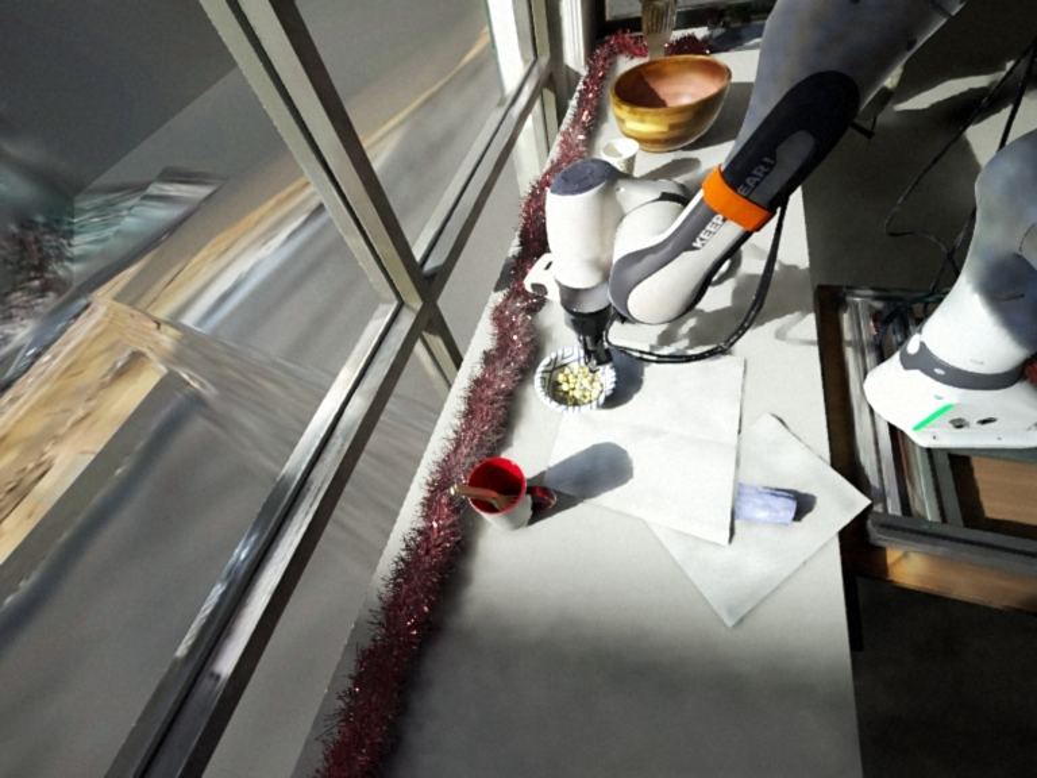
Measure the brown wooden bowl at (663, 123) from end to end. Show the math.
True span ≈ 27.1 cm
Edge pixels: (612, 104), (722, 104)
Span in pixels = 722 - 612 = 110 px
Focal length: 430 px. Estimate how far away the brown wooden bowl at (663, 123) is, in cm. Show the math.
Depth = focal length · true span / span in pixels = 430 · 27.1 / 110 = 105.9 cm
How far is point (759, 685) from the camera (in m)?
0.525
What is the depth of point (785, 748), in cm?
49.0
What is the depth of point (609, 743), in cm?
52.1
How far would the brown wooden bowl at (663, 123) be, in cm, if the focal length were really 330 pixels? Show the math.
Depth = focal length · true span / span in pixels = 330 · 27.1 / 110 = 81.3 cm
